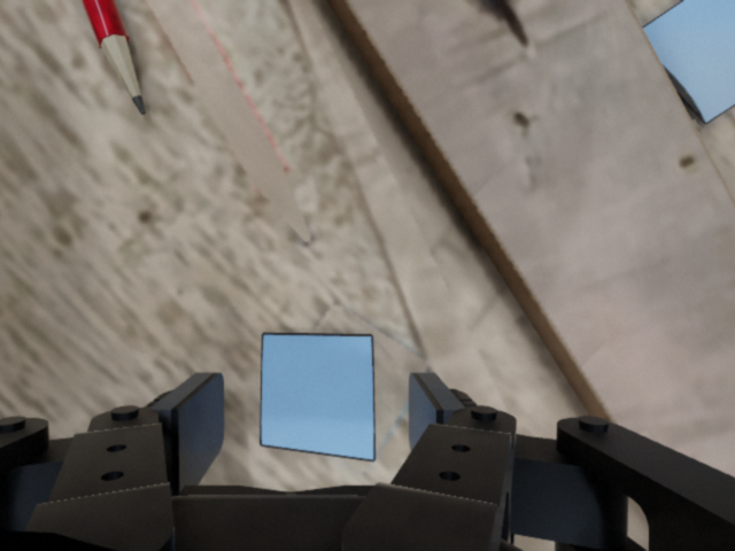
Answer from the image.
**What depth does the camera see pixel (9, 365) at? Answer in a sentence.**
The distance between the lens and pixel (9, 365) is 5.9 inches.

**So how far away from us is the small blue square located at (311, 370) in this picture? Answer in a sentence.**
The camera depth at the small blue square located at (311, 370) is 6.0 inches.

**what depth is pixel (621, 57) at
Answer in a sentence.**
The camera sees pixel (621, 57) at a depth of 5.5 inches.

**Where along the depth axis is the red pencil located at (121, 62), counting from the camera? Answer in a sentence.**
From the viewpoint of this photo, the red pencil located at (121, 62) is 5.6 inches away.

